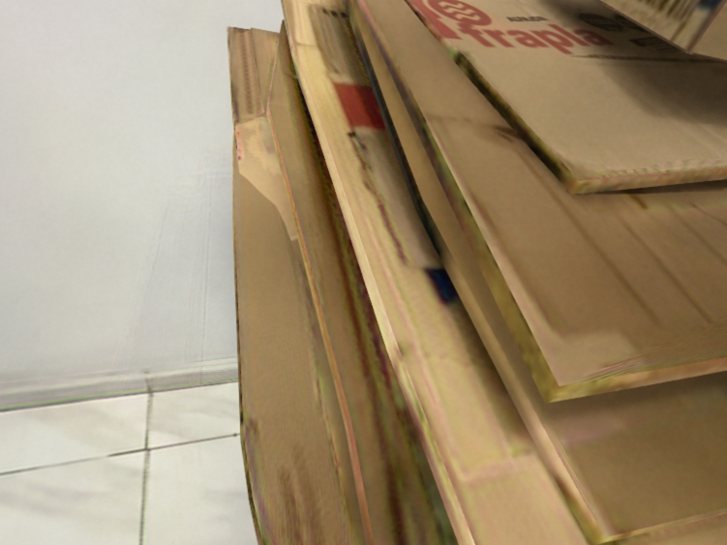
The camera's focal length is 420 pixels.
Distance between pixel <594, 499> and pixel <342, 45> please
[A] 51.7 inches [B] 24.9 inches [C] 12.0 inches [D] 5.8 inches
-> [C]
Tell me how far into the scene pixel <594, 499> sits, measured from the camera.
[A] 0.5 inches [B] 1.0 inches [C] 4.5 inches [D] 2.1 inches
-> [C]
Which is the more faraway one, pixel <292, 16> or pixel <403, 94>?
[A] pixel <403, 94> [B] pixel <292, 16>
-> [B]
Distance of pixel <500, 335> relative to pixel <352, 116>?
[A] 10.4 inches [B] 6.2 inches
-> [B]
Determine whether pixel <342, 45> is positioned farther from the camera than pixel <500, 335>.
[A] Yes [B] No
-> [A]
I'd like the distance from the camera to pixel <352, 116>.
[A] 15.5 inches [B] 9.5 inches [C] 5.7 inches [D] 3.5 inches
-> [B]
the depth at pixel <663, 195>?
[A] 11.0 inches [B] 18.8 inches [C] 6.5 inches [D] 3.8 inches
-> [C]
